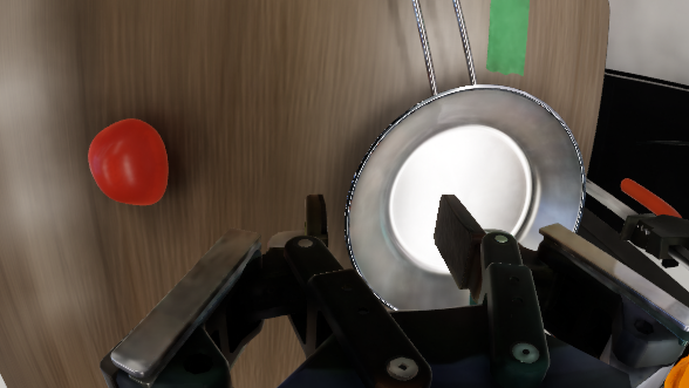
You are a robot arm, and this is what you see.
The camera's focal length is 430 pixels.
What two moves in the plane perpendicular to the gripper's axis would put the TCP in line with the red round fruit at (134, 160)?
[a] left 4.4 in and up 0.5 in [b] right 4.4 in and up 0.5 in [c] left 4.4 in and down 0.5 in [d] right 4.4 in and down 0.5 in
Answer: a
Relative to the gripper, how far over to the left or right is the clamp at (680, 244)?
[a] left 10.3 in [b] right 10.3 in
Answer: b
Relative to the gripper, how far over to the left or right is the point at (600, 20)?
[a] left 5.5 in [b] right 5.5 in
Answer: b
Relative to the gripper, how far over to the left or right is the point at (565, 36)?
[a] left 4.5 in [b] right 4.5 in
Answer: b
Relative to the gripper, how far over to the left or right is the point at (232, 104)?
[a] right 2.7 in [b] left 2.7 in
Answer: b
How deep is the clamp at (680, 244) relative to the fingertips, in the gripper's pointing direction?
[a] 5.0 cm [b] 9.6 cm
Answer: a
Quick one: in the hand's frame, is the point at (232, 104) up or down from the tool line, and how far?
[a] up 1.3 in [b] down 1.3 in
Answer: a
